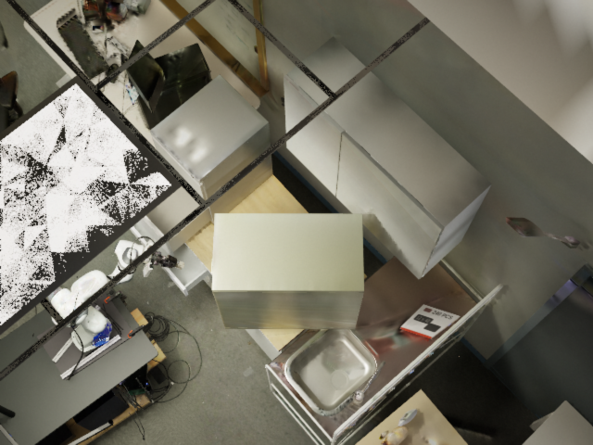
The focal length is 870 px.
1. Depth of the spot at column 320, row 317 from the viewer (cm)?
451 cm.
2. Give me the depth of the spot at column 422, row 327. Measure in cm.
470 cm.
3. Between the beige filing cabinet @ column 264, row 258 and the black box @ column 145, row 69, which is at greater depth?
The black box.
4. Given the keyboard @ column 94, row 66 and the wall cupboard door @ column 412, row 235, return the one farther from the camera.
The keyboard.
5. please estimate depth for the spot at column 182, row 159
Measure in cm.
436 cm.
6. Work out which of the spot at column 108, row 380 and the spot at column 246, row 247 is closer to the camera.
The spot at column 246, row 247.
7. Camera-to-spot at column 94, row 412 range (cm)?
497 cm.
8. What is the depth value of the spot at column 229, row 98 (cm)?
447 cm.
